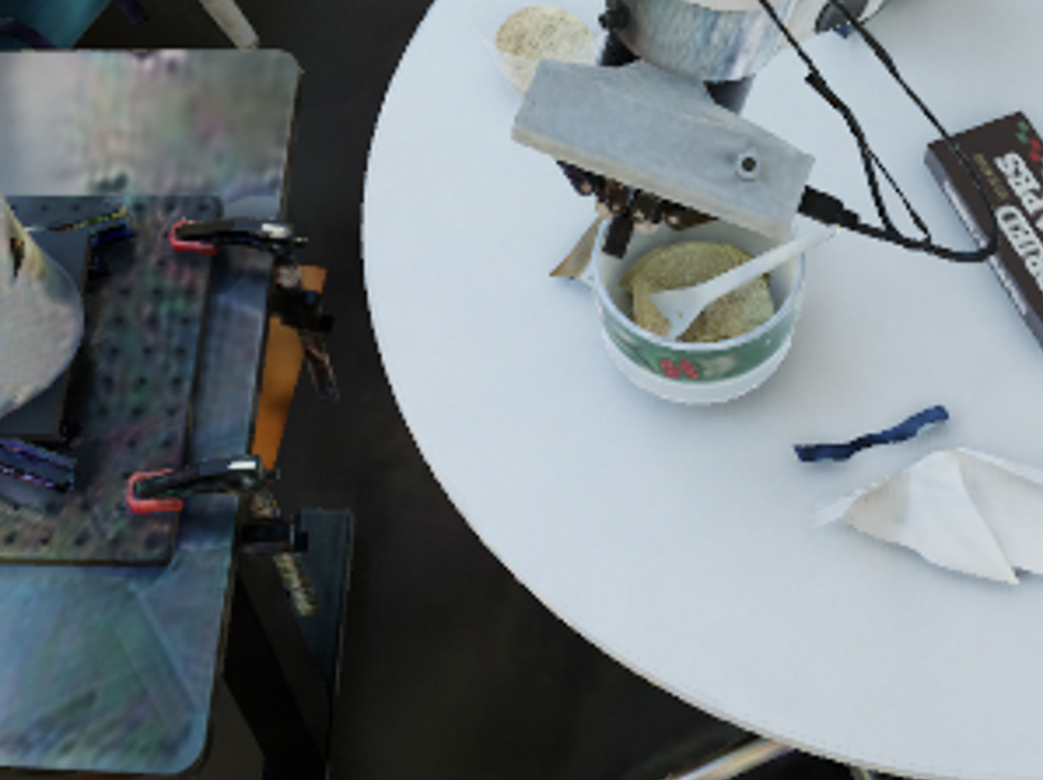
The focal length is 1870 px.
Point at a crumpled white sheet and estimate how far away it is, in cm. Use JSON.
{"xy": [981, 505], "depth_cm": 104.5}
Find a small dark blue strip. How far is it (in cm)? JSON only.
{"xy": [827, 452], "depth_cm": 107.9}
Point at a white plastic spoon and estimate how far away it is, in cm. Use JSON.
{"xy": [705, 292], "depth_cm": 109.2}
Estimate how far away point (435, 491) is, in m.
2.271
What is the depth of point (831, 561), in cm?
105.1
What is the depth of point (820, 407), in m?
1.104
